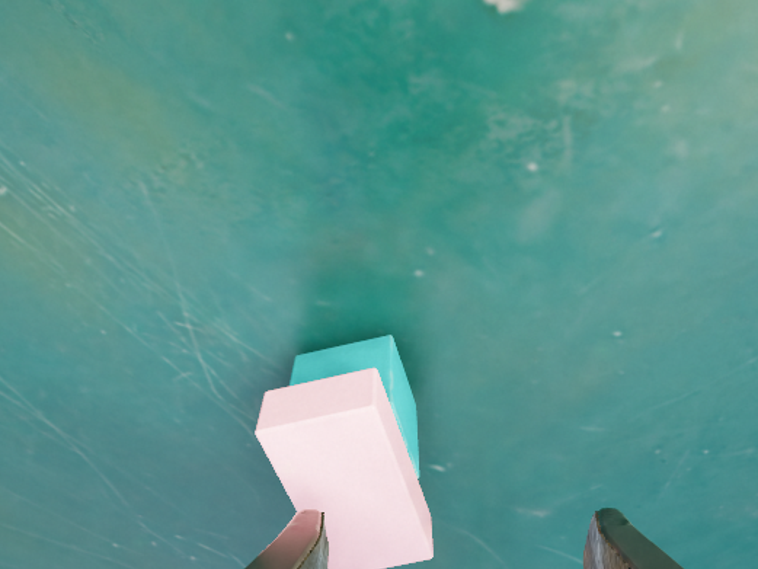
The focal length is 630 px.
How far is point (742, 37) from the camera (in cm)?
14.7
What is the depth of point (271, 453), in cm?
14.6
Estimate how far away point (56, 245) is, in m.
0.164
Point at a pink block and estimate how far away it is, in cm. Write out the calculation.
Pixel: (349, 418)
Endpoints: (289, 496), (407, 453)
Apparent span = √((407 − 289)² + (496 − 453)²) = 126 px
Real span ≈ 3.0 cm
Depth = focal length × real span ÷ apparent span = 630 × 3.0 ÷ 126 = 15.0 cm
